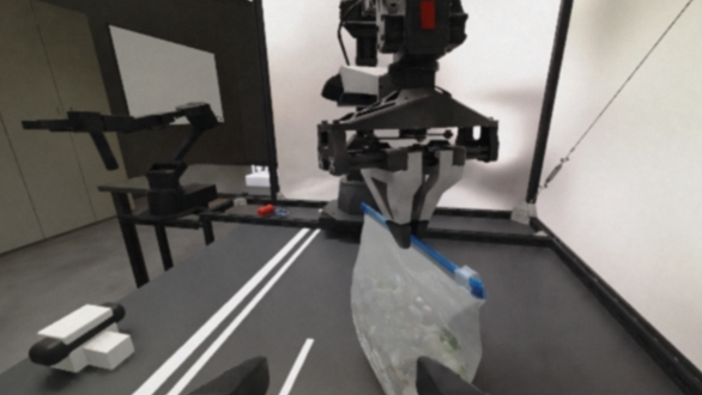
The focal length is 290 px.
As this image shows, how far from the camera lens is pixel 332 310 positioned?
42.8 cm

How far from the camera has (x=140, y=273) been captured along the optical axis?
899 millimetres

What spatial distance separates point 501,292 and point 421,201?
0.321m

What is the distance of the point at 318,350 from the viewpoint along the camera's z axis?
0.357 metres

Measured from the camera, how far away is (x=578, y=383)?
299 millimetres

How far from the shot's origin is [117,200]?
4.521 feet

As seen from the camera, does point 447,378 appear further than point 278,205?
No

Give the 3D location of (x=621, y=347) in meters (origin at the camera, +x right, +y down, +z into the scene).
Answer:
(0.337, 0.187, 0.343)

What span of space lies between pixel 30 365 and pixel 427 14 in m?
0.557

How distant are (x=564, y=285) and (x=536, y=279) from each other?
42 millimetres

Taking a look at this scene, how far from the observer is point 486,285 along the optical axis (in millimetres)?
478

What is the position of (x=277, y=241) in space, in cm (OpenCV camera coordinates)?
(-16.9, 10.2, 66.9)

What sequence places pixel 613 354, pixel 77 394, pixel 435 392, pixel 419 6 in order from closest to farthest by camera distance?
pixel 435 392, pixel 419 6, pixel 77 394, pixel 613 354

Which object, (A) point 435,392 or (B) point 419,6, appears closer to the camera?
(A) point 435,392

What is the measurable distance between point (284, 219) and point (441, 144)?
1.873ft

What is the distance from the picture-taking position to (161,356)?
35.7 cm

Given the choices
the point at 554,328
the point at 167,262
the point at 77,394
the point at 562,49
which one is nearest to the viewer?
the point at 77,394

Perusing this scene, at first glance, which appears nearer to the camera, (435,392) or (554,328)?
(435,392)

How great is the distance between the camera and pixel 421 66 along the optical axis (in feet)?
0.677

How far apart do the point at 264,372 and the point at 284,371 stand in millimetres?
270

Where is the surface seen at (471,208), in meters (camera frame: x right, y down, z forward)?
(0.341, 0.032, 0.797)

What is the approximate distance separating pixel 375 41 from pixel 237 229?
1.784 feet

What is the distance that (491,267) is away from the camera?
0.533 meters
